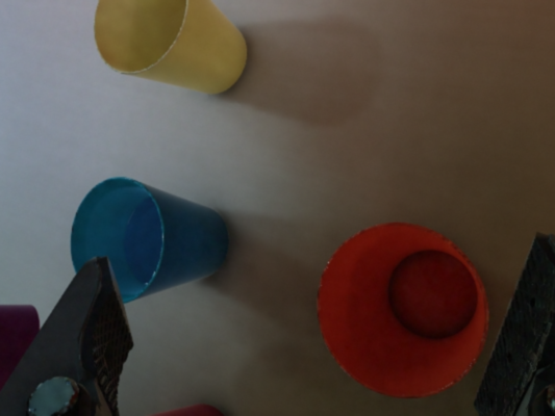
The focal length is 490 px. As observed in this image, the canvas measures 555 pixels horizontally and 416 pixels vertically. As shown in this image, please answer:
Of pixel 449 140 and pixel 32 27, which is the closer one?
pixel 449 140

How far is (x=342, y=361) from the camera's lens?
0.220 meters

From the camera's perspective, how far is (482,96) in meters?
0.275

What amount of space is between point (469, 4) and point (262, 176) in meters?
0.168

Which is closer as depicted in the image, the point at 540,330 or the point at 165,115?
the point at 540,330

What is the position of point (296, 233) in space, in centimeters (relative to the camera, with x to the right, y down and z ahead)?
(1.3, 1.7, 32.5)

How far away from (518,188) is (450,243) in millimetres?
91

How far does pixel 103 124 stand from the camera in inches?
16.52

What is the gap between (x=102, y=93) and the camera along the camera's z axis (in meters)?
0.423

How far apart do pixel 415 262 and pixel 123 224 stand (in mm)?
194

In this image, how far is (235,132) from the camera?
35.5 cm

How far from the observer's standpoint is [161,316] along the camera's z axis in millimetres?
374

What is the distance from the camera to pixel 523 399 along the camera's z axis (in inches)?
3.40

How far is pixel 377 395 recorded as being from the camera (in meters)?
0.291

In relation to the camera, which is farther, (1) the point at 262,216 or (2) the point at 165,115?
(2) the point at 165,115

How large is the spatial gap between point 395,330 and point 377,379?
0.059 meters

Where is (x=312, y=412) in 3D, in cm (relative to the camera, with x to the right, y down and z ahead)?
(2.3, 13.0, 31.0)

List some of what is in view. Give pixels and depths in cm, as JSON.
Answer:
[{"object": "blue plastic cup", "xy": [143, 259], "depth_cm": 33.0}, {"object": "orange-red plastic cup", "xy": [387, 297], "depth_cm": 28.8}]
